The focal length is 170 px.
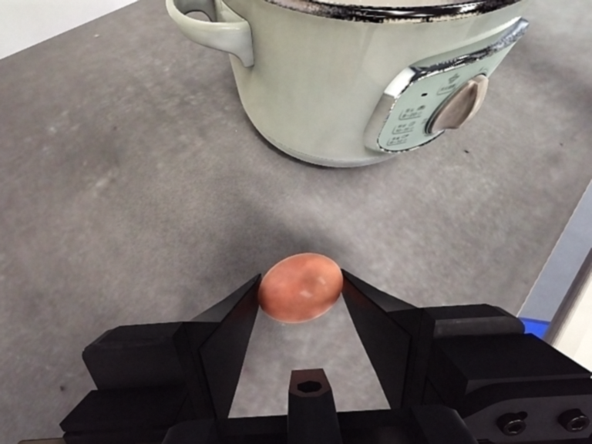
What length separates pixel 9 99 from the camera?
26.0 centimetres

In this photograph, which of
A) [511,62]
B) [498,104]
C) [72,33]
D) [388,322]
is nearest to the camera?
[388,322]

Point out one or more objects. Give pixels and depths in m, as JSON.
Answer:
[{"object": "brown egg", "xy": [284, 287], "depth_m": 0.099}]

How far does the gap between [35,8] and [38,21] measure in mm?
18

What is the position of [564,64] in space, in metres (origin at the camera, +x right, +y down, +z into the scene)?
(0.420, -0.246, 0.270)

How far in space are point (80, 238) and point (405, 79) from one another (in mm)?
330

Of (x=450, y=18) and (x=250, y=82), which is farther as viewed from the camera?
(x=250, y=82)

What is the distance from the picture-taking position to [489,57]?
4.09 inches

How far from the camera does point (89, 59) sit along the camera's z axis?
0.946ft

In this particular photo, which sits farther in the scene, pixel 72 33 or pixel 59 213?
pixel 72 33

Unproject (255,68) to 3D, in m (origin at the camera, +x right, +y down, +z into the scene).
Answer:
(-0.030, -0.115, 0.130)

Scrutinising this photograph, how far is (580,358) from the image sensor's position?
0.483 feet

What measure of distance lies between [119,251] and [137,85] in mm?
261

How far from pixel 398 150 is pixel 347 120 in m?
0.057

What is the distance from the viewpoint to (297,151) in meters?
0.176

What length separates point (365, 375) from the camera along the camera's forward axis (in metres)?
0.147

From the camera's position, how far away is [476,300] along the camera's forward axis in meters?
0.165

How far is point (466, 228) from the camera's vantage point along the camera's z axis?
0.614 feet
